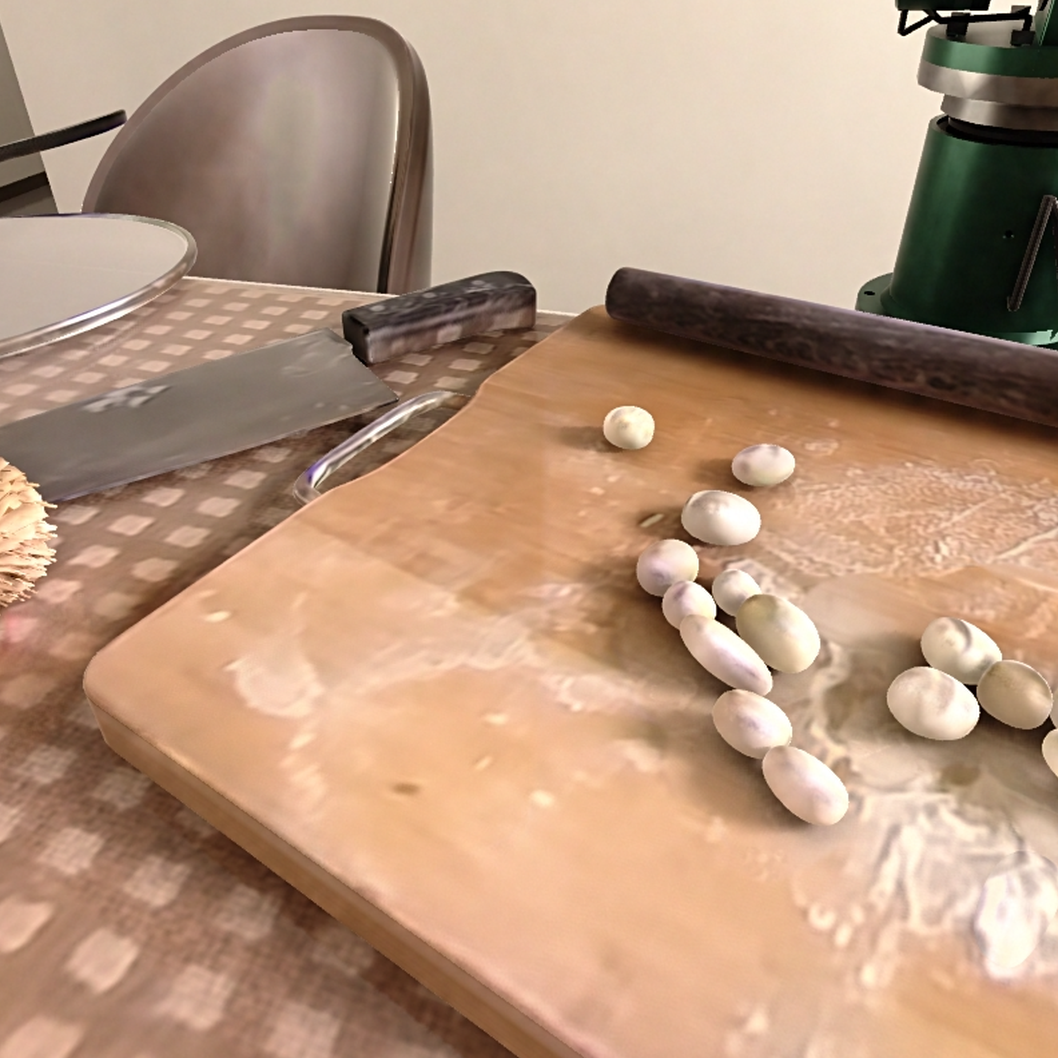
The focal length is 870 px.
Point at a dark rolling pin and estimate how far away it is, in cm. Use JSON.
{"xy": [874, 342], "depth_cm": 32.1}
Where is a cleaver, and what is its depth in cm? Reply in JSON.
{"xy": [251, 392], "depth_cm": 38.4}
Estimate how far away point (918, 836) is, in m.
0.180
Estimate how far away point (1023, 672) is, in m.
0.197
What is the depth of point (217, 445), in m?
0.349
